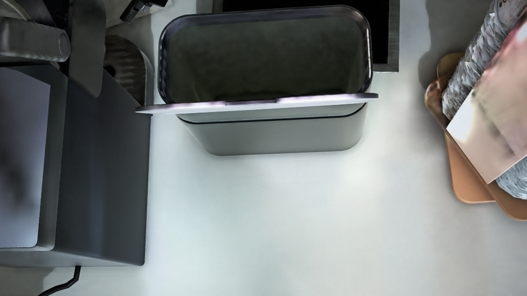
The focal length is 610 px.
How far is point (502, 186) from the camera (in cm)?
78.7
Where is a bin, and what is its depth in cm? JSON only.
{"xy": [235, 101], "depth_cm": 55.5}
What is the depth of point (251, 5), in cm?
124.4
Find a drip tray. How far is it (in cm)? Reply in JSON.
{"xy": [150, 96], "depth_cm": 90.0}
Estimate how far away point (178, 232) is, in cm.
86.4
